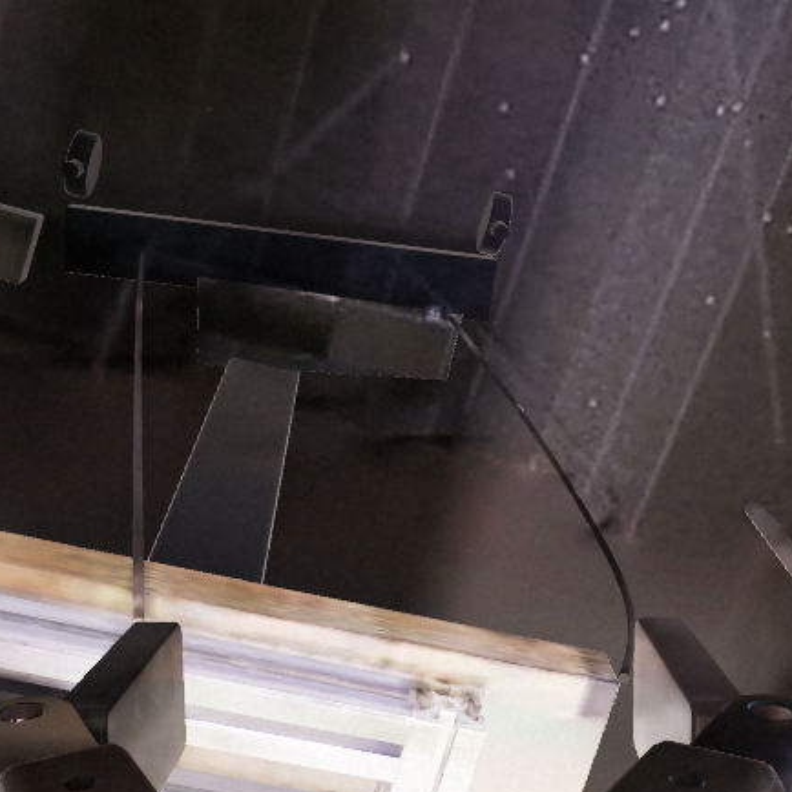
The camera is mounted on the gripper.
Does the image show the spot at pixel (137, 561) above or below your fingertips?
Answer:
above
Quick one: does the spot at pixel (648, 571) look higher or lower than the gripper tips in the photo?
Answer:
higher
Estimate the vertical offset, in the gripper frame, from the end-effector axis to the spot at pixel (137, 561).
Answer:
down by 6.2 centimeters
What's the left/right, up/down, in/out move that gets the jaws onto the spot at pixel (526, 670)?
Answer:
right by 4.8 centimeters; down by 11.8 centimeters; forward by 31.4 centimeters
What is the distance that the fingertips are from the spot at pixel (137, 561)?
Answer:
around 34.1 centimeters
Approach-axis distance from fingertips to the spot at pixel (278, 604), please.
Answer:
around 30.9 centimeters
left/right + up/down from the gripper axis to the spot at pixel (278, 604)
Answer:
left by 6.9 centimeters; down by 8.4 centimeters
